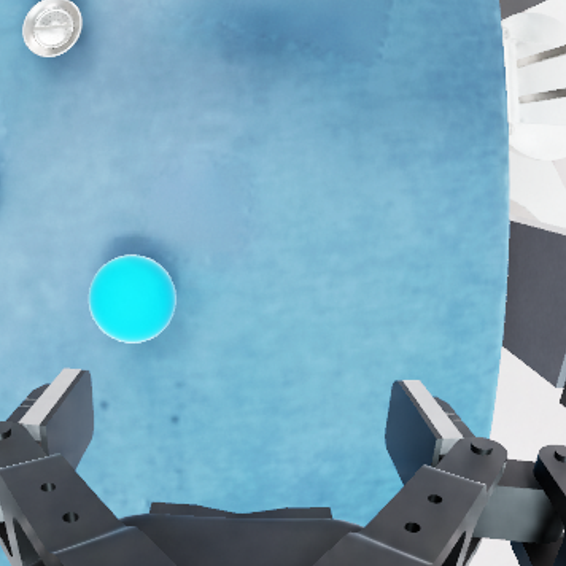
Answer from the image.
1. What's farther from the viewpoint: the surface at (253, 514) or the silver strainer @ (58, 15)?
silver strainer @ (58, 15)
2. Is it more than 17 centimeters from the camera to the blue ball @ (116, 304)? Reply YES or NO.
YES
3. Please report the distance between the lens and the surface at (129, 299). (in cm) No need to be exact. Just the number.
34
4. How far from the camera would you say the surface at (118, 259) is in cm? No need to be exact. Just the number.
35
